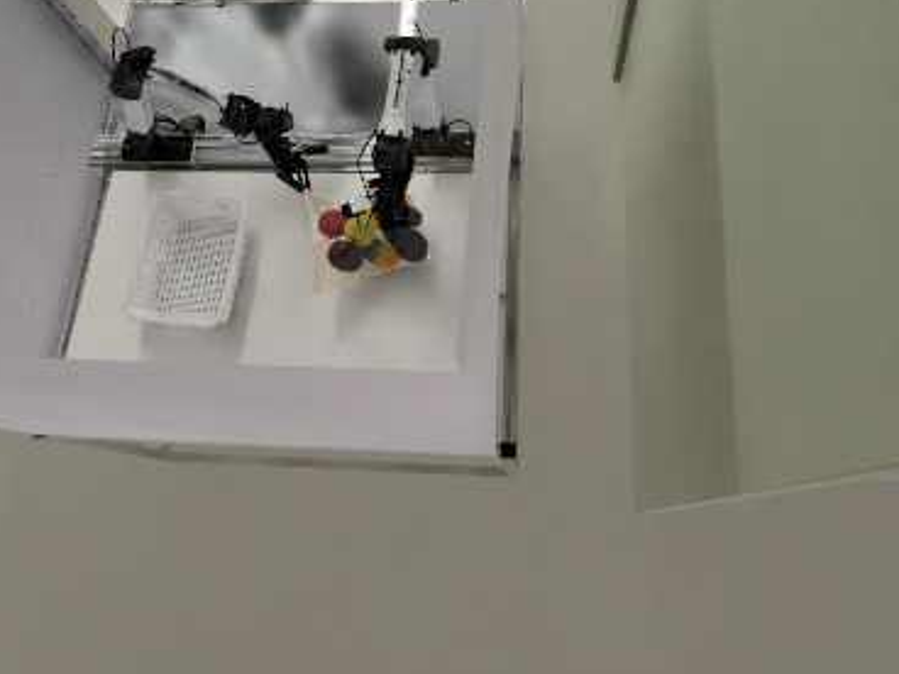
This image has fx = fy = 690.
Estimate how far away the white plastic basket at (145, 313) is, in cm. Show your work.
True span ≈ 35.5 cm
Edges: (173, 324), (202, 193)
Span in the image = √((202 - 173)² + (324 - 193)²) = 134 px
Depth = focal length · true span / span in the image = 690 · 35.5 / 134 = 182.8 cm
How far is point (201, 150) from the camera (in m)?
1.931
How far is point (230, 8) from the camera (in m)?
2.105
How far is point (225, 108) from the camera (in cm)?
161.8
